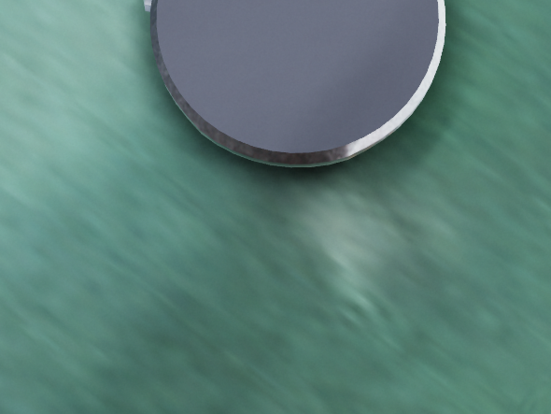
From the lens, pixel (334, 131) is about 173 mm away.
The range from the camera to pixel (202, 72) is 175 mm.
The camera depth at pixel (315, 18) is 176 mm.
Pixel (179, 1) lies at roughly 177 mm from the camera.
The range from the camera to pixel (217, 100) is 174 mm.
In camera coordinates, pixel (203, 7) has a depth of 177 mm.
Looking through the camera, pixel (430, 42) is about 175 mm away.
